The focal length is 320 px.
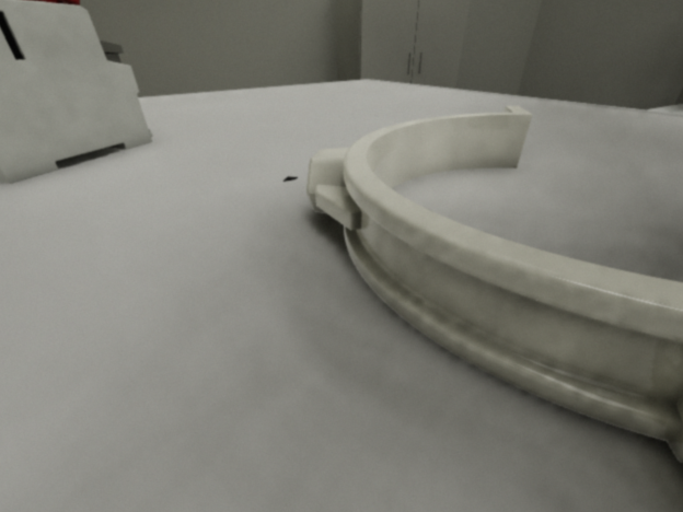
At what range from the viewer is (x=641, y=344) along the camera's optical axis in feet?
0.126

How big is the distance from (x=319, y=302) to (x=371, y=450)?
2.9 cm

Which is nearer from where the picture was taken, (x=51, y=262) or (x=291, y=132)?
(x=51, y=262)

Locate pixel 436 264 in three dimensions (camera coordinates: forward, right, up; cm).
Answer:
(5.1, 1.5, -0.1)

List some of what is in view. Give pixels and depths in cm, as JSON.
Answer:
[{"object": "white circuit breaker", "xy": [18, 72], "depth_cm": 12.3}, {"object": "white pipe clamp", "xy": [643, 374], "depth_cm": 4.0}]

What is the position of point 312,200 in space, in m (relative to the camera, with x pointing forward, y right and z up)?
(0.089, -0.009, 0.016)

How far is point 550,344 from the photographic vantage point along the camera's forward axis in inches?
1.74

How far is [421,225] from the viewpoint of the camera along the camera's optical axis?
4.8cm

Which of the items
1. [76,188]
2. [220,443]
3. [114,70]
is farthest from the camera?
[114,70]

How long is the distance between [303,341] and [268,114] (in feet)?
0.806

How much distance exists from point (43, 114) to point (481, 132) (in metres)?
0.185

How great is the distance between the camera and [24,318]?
0.060m

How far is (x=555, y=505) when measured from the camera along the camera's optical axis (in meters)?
0.036

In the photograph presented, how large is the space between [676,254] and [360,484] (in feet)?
0.295

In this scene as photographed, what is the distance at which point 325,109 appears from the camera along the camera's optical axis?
26.6 cm

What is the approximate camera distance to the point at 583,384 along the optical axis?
1.70 inches

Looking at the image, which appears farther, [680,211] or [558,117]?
[558,117]

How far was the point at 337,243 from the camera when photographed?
0.273 ft
